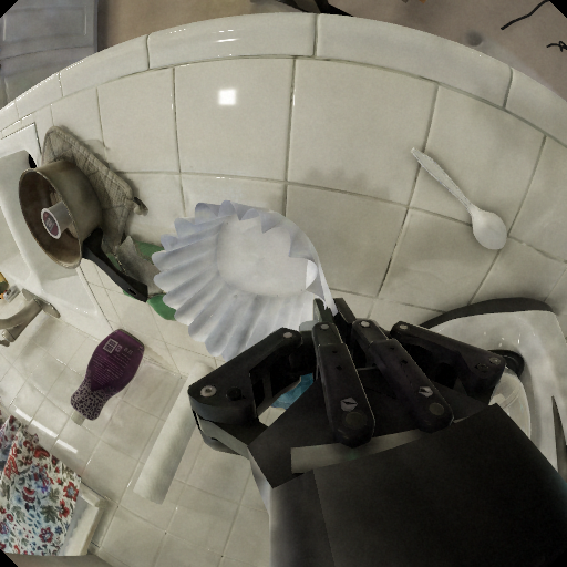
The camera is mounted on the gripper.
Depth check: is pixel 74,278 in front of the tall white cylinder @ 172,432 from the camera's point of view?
No

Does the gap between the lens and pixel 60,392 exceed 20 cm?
Yes

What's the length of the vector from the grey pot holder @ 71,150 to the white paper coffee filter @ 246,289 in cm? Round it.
30 cm

